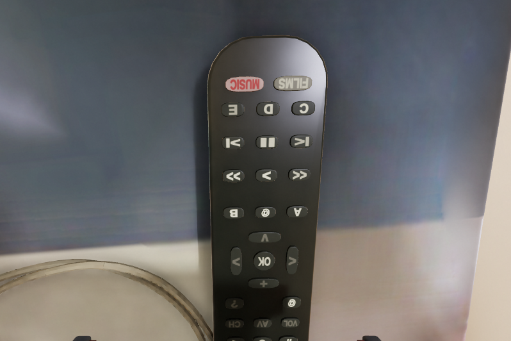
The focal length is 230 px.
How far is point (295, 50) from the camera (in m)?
0.091
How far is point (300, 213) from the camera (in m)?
0.106
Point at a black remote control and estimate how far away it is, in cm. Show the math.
Pixel: (257, 209)
Endpoints: (210, 225), (316, 225)
Span in pixels = 316 − 210 = 106 px
True span ≈ 5.1 cm
Depth = focal length × true span ÷ span in pixels = 230 × 5.1 ÷ 106 = 11.1 cm
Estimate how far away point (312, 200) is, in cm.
10.6
